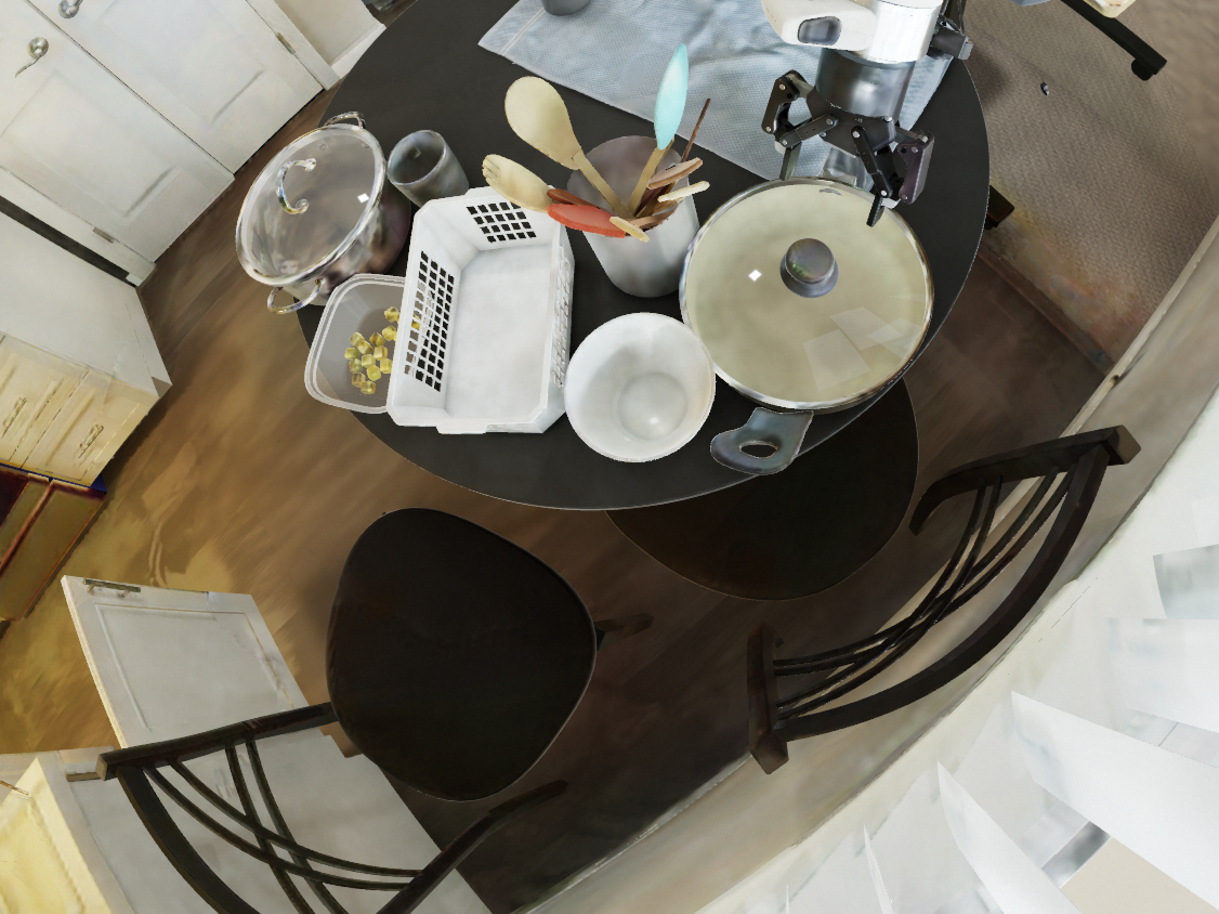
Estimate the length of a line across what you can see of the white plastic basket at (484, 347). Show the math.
Real span ≈ 20.0 cm
Edges: (401, 305), (571, 317)
Span in pixels = √((571 - 401)² + (317 - 305)²) = 170 px
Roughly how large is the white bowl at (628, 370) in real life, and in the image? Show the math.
Real span ≈ 15.6 cm
Edges: (564, 387), (715, 387)
Span in pixels = 715 - 564 = 151 px
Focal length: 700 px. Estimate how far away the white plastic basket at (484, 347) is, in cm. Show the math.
Depth = focal length × real span / span in pixels = 700 × 20.0 / 170 = 82.4 cm
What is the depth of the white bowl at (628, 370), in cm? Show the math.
Depth = focal length × real span / span in pixels = 700 × 15.6 / 151 = 72.3 cm
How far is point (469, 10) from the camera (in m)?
1.064
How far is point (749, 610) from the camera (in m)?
1.421
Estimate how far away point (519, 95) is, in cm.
65.8
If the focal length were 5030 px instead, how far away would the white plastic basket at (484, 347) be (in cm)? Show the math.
Depth = focal length × real span / span in pixels = 5030 × 20.0 / 170 = 591.8 cm
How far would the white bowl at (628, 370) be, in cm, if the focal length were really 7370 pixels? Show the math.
Depth = focal length × real span / span in pixels = 7370 × 15.6 / 151 = 761.4 cm
